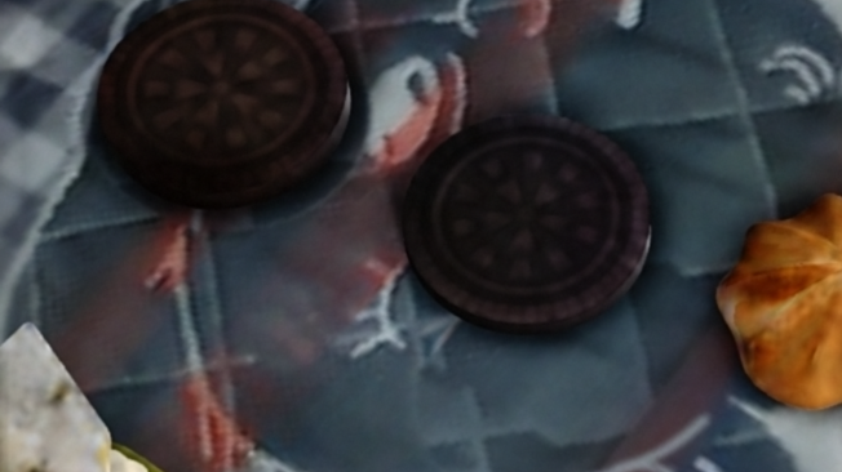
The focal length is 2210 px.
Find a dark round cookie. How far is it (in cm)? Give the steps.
Location: (539, 259)
Endpoints: (401, 224), (650, 224)
Apparent size = 650 - 401 = 249 px
Actual size: about 4.5 cm
Depth = focal length * actual size / apparent size = 2210 * 4.5 / 249 = 39.9 cm
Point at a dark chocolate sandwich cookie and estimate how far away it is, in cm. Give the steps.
Location: (220, 85)
Endpoints: (106, 140), (343, 61)
Apparent size = sqrt((343 - 106)^2 + (140 - 61)^2) = 250 px
Actual size: about 4.7 cm
Depth = focal length * actual size / apparent size = 2210 * 4.7 / 250 = 41.5 cm
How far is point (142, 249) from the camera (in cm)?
40.4
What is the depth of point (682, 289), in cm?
39.4
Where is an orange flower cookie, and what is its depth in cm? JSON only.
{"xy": [800, 308], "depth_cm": 37.8}
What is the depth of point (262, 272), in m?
0.400
